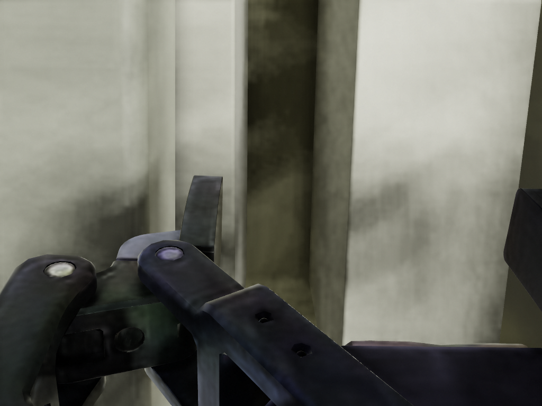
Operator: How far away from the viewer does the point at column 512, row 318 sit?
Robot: About 297 mm
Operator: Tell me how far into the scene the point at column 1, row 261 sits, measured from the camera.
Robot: About 168 mm
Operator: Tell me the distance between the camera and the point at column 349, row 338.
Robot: About 241 mm
